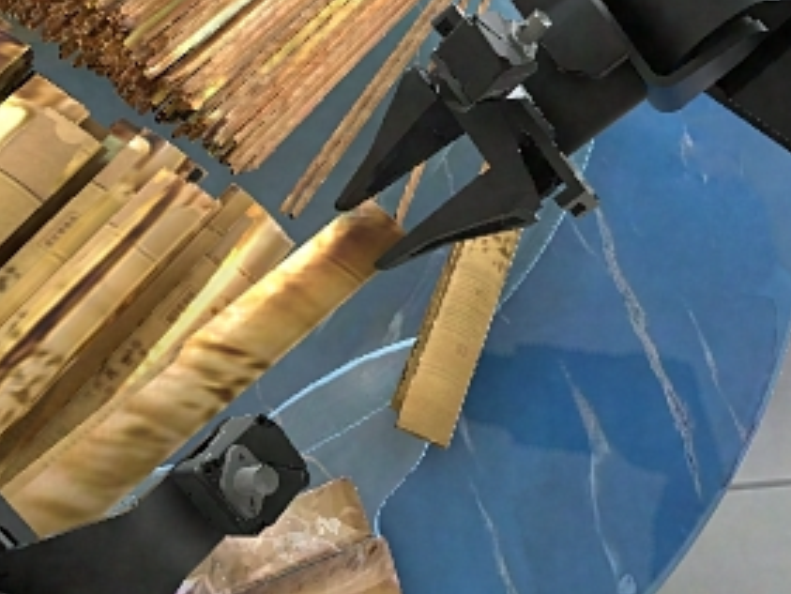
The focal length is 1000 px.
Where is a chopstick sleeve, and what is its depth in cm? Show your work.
Position in the image: (139, 429)
Opposite edges: (185, 341), (233, 400)
Span in pixels = sqrt((233 - 185)^2 + (400 - 341)^2) = 76 px
True span: about 3.3 cm
Depth = focal length * true span / span in pixels = 1000 * 3.3 / 76 = 43.4 cm
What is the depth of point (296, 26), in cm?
62.5
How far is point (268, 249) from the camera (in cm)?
55.9
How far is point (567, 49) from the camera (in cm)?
41.5
